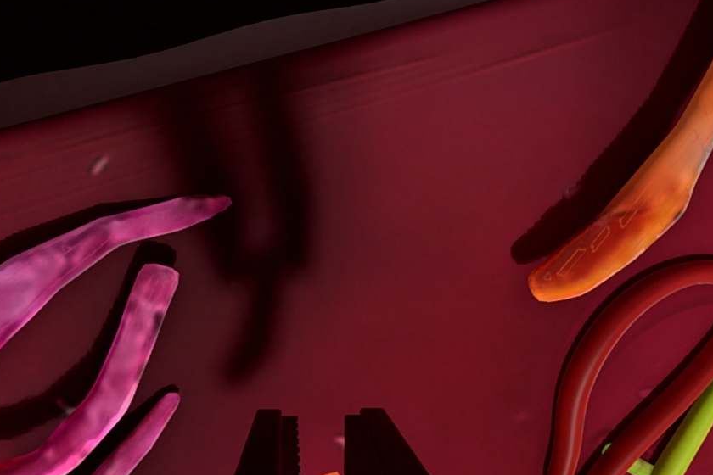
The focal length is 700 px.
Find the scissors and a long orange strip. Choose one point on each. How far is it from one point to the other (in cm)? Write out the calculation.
Scissors: at (693, 384), depth ≈ 21.3 cm
Long orange strip: at (647, 194), depth ≈ 18.0 cm
Difference in the image plane ≈ 6.3 cm
Depth difference = 21.3 - 18.0 = 3.3 cm
Total distance = √(difference in the image plane² + depth difference²) = √(6.3² + 3.3²) = 7.1 cm
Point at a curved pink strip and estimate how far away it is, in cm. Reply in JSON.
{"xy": [155, 298], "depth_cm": 16.7}
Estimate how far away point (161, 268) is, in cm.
16.8
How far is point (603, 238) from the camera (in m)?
0.18
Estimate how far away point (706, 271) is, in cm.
20.3
